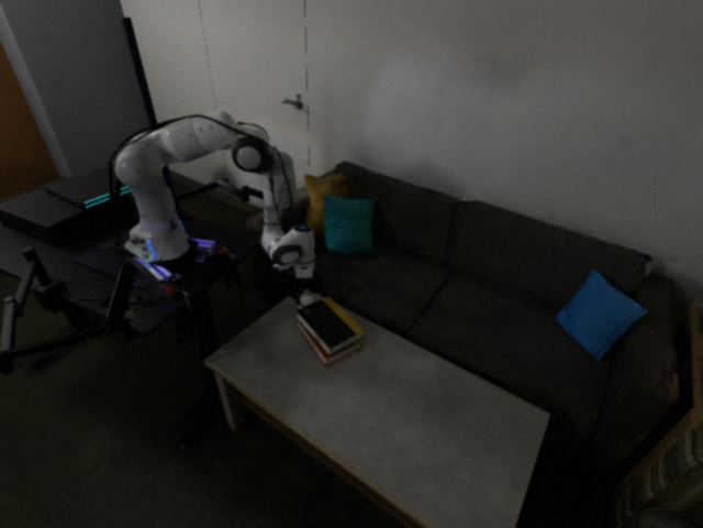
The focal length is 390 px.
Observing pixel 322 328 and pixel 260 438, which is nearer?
pixel 322 328

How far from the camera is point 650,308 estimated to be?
150.4 centimetres

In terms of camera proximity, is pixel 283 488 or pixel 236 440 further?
pixel 236 440

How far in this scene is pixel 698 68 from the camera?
1339 millimetres

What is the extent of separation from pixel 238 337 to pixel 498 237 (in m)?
1.252

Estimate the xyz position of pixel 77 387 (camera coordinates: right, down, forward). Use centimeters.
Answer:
(-130.1, 58.7, 183.1)

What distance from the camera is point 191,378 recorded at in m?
1.894

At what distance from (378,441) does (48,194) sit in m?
1.632

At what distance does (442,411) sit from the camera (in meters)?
1.300

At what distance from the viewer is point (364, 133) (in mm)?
2242

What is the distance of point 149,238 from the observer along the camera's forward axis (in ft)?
4.179

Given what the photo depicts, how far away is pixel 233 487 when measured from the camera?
4.918 ft

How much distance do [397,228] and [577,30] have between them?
3.661 ft

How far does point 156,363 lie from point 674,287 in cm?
246.2

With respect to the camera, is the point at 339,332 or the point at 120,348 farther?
the point at 120,348

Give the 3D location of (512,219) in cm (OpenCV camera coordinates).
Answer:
(74.5, -20.6, 178.4)

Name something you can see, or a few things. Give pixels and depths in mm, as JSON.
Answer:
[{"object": "black book", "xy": [334, 325], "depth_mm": 1486}, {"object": "blue cushion", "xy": [604, 326], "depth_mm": 1505}, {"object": "teal cushion", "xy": [348, 226], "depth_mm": 1966}, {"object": "flat black slab", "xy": [89, 189], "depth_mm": 1592}, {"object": "red book", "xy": [325, 360], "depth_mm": 1424}]

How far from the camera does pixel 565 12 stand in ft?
4.830
